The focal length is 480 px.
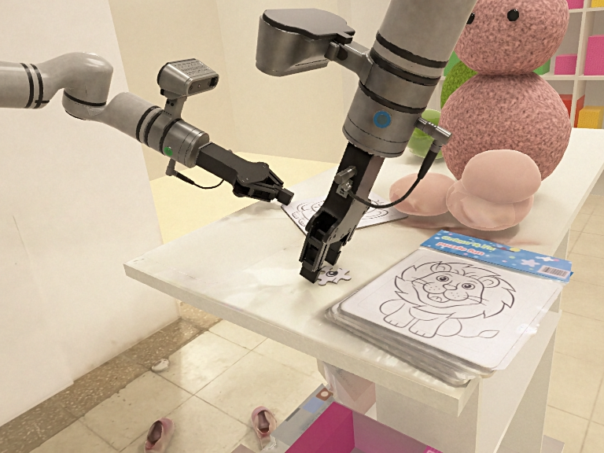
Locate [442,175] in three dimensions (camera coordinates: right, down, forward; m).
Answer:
(0.178, -0.064, 0.600)

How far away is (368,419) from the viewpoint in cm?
72.9

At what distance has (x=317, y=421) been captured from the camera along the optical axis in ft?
2.411

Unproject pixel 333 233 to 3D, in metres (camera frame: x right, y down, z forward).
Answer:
(0.028, 0.007, 0.420)

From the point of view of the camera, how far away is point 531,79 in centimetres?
56.7

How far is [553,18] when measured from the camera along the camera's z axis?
515mm

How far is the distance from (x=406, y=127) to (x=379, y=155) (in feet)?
0.101

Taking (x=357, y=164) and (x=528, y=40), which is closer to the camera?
(x=357, y=164)

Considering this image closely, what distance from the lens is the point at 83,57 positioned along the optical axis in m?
0.672

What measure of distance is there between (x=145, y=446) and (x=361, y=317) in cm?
139.5

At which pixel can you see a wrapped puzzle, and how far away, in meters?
(432,291), 0.410 meters

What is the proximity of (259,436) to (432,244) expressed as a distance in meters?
1.277

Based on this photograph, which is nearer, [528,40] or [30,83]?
[528,40]

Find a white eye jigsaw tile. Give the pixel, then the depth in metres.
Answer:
[333, 274], 0.482 metres

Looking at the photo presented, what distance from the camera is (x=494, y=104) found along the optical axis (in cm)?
56.1

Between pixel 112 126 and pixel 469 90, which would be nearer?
pixel 469 90

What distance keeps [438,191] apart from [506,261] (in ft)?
0.480

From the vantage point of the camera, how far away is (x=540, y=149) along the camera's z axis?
21.86 inches

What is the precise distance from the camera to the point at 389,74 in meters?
0.346
